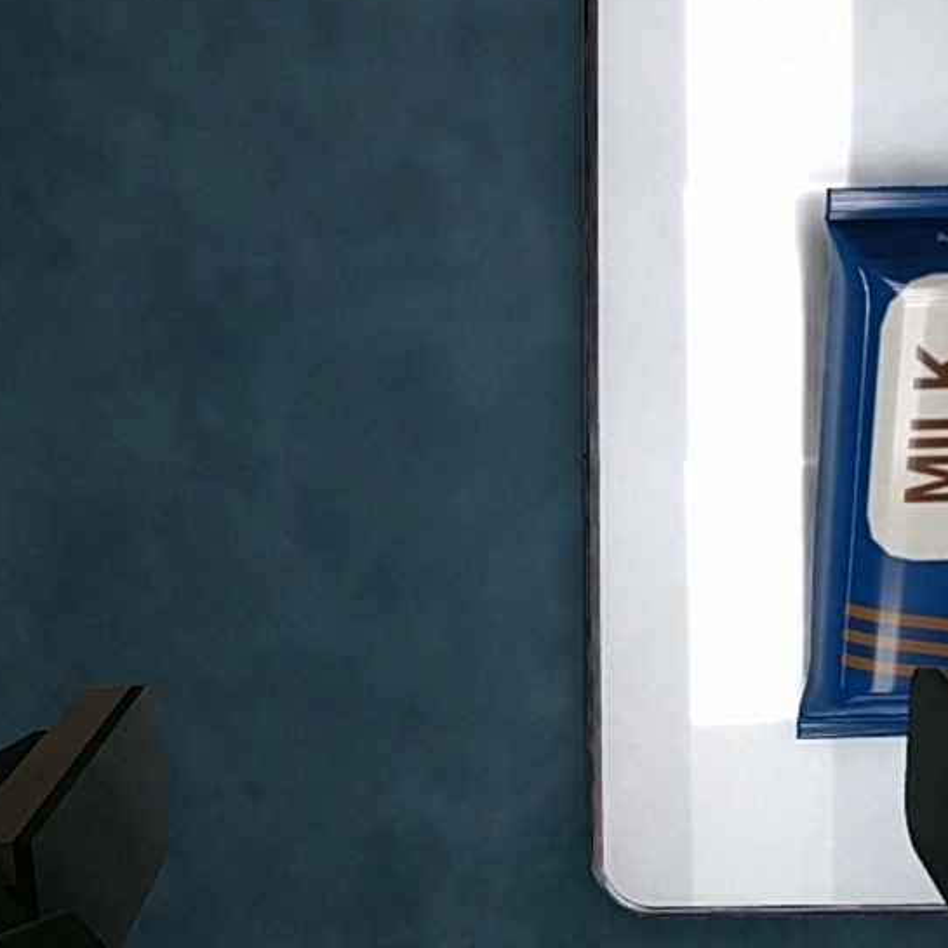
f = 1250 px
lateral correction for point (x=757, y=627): right
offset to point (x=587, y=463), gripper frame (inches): 0.5 to the right, 0.1 up, 5.2 forward
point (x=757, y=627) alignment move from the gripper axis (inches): 2.1 to the right, 1.4 down
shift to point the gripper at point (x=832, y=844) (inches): 2.9 to the right, 3.6 down
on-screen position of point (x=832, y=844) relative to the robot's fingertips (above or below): below
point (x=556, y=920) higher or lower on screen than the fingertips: lower
